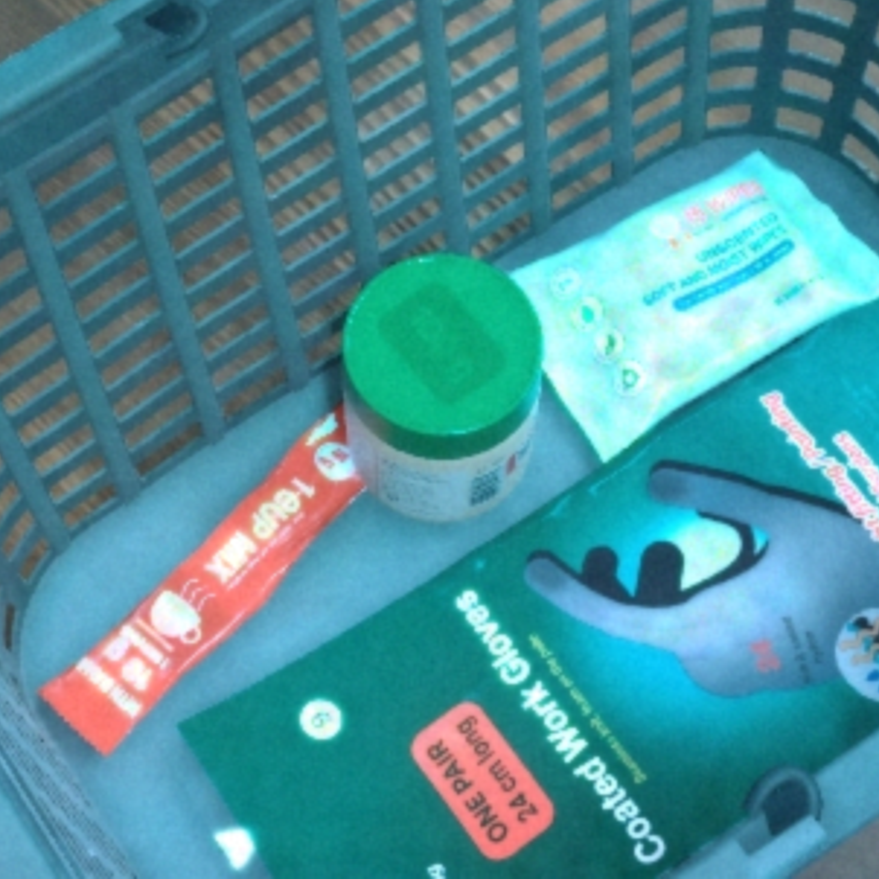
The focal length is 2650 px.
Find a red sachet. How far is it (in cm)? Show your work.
Position in the image: (106, 697)
Edges: (195, 551), (255, 613)
Span in pixels = √((255 - 195)² + (613 - 551)²) = 86 px
Real span ≈ 3.1 cm
Depth = focal length × real span / span in pixels = 2650 × 3.1 / 86 = 95.5 cm
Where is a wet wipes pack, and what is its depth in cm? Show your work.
Position in the image: (647, 272)
Edges: (650, 207), (745, 366)
Span in pixels = √((745 - 650)² + (366 - 207)²) = 185 px
Real span ≈ 6.9 cm
Depth = focal length × real span / span in pixels = 2650 × 6.9 / 185 = 98.8 cm
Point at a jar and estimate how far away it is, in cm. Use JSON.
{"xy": [443, 481], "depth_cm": 89.8}
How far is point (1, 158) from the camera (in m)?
0.757
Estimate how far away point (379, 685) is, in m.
0.906
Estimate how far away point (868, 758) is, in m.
0.638
